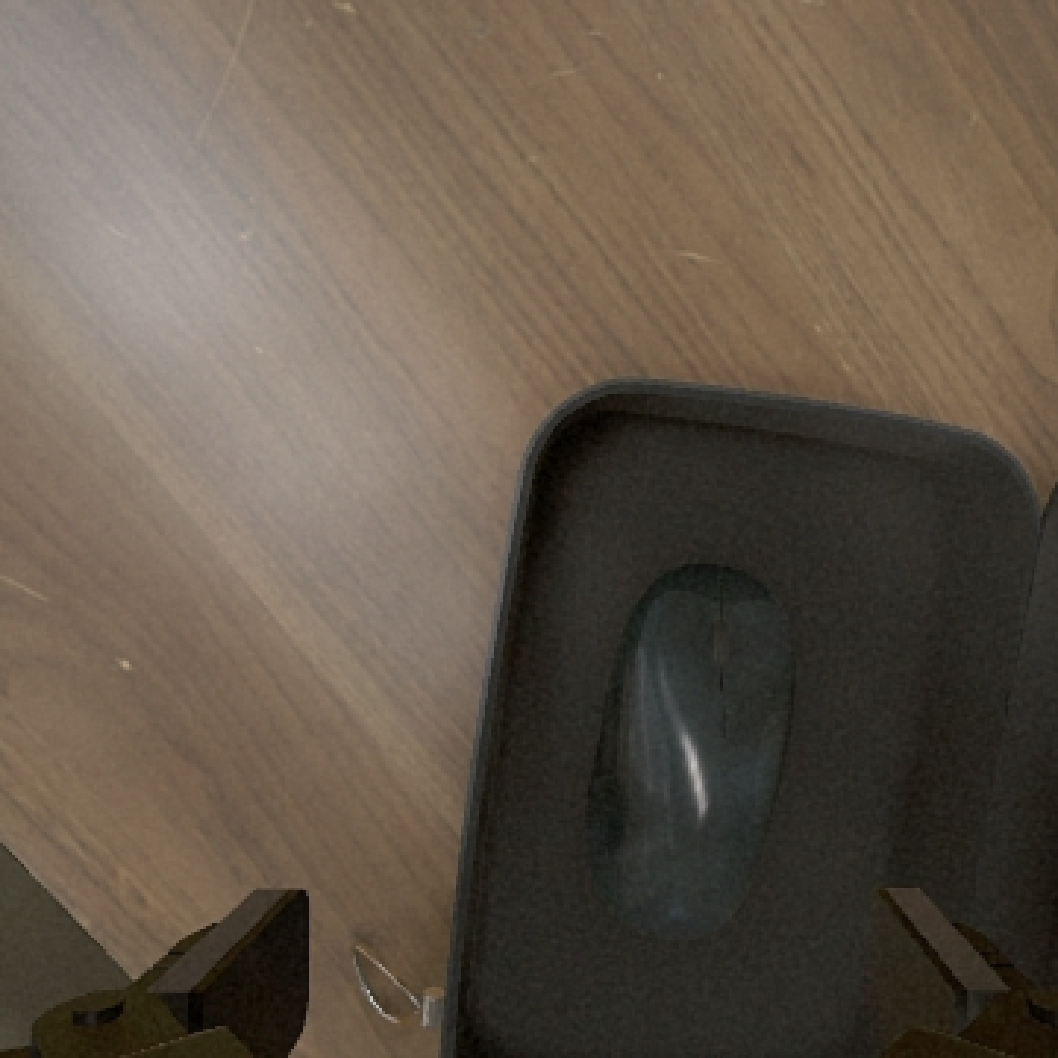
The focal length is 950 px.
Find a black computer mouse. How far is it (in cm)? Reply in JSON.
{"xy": [677, 680], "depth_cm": 28.7}
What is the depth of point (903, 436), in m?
0.28
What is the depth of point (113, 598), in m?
0.29
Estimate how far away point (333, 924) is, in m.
0.31
